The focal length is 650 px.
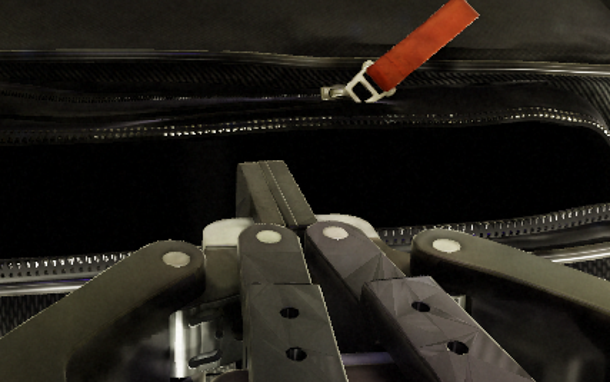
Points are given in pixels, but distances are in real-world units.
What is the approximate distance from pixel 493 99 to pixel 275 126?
8.5 centimetres

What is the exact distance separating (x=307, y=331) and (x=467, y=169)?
37.3cm

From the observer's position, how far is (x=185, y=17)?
24.2 cm

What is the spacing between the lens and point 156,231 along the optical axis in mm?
419

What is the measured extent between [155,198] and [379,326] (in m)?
0.318

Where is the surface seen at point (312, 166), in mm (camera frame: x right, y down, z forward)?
(2, -16, 423)

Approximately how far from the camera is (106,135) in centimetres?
19.7

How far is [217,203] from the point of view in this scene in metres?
0.421

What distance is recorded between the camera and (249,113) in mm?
209

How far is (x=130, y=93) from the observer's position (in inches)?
8.54

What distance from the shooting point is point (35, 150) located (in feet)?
1.210

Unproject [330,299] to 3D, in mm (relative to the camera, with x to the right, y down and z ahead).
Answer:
(3, 18, 121)

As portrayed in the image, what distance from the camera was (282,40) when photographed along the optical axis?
24.0 cm

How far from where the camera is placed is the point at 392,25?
10.40 inches

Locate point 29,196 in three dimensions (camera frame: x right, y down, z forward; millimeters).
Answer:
(-170, 5, 384)
